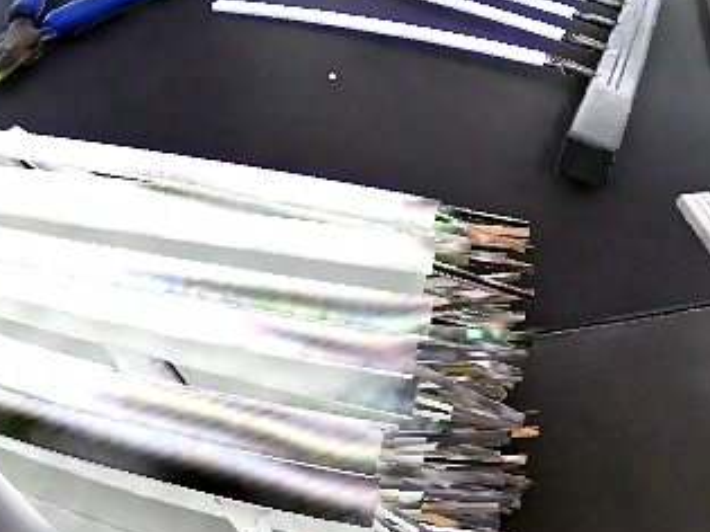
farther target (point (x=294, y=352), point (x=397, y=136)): point (x=397, y=136)
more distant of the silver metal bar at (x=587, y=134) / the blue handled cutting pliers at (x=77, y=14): the blue handled cutting pliers
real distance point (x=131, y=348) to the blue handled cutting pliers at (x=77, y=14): 7.3 inches
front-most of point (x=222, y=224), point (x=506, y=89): point (x=222, y=224)
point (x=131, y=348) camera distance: 4.5 inches
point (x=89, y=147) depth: 5.7 inches
